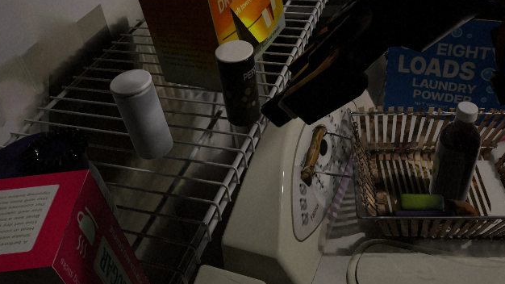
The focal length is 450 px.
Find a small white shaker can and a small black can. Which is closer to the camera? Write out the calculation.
Small white shaker can: at (139, 94), depth ≈ 44.3 cm
Small black can: at (242, 99), depth ≈ 49.4 cm
Compare the depths: 44.3 < 49.4
Answer: small white shaker can
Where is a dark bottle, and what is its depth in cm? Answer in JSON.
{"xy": [444, 170], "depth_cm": 74.5}
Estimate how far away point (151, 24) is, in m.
0.565
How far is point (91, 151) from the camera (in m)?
0.754
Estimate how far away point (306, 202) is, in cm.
72.8
